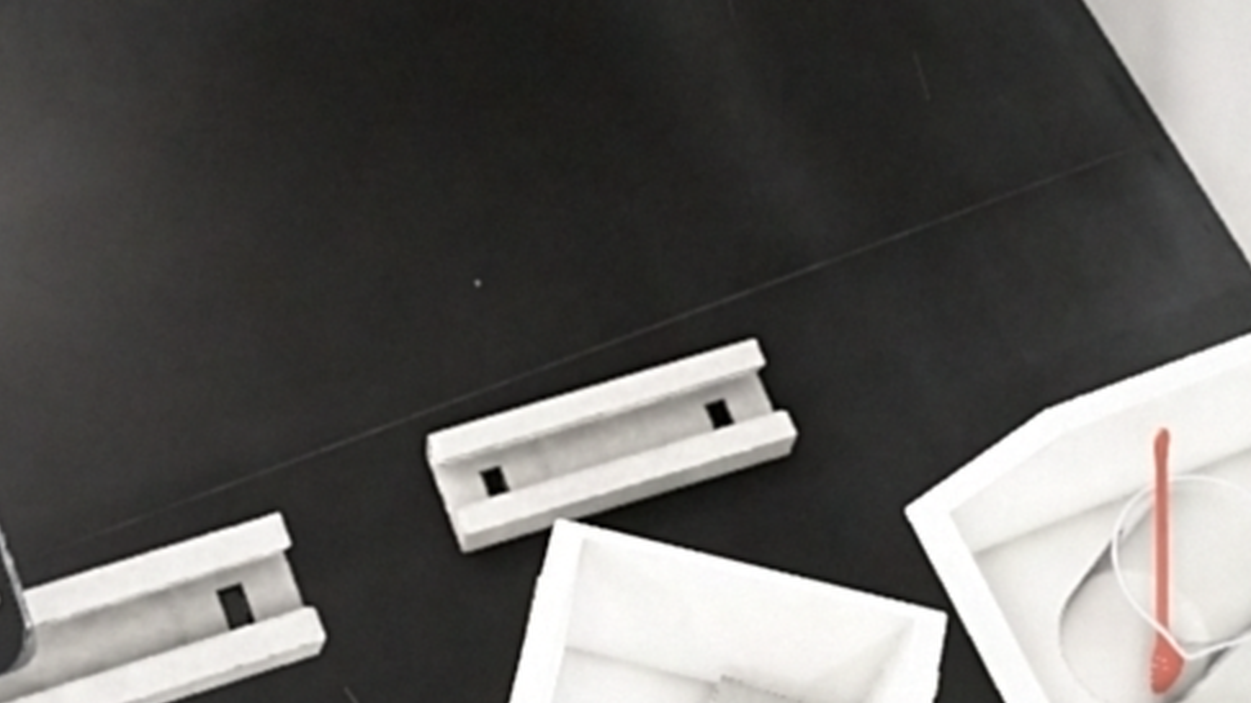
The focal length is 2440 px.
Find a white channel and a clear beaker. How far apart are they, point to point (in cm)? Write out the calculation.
White channel: at (626, 464), depth ≈ 103.5 cm
Clear beaker: at (1113, 603), depth ≈ 95.2 cm
Difference across the image ≈ 19.0 cm
Depth difference = 103.5 - 95.2 = 8.3 cm
Straight-line distance = sqrt(difference across the image^2 + depth difference^2) = sqrt(19.0^2 + 8.3^2) = 20.7 cm
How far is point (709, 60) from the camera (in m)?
1.143
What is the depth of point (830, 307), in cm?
109.2
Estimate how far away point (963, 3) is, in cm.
116.0
